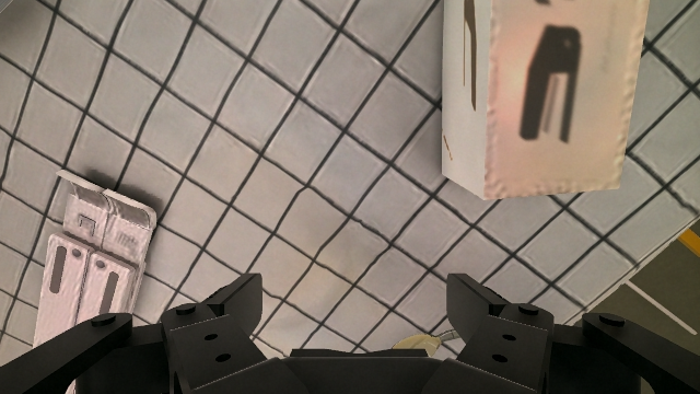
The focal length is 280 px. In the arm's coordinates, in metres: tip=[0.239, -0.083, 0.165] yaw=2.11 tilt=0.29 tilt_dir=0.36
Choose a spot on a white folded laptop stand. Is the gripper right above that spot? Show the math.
White folded laptop stand: at (92, 256)
Where the gripper would land: (358, 223)
Offset right in the image ~ -0.200 m
Offset up in the image ~ -0.024 m
Image right, in the arm's axes = (cos(yaw), sin(yaw)) = (cos(2.11), sin(2.11)) = (-0.513, 0.858)
Image up, in the arm's axes = (-sin(yaw), cos(yaw)) = (-0.858, -0.513)
Move = offset right * image right + offset up * image up = -0.200 * (-0.513, 0.858) + (-0.024) * (-0.858, -0.513) = (0.123, -0.159) m
Goal = tip + move = (0.239, -0.083) + (0.123, -0.159) = (0.362, -0.242) m
Distance to move = sqrt(0.123**2 + (-0.159)**2) = 0.201 m
Lined up (within 0.02 m)? 0.201 >= 0.02, so no
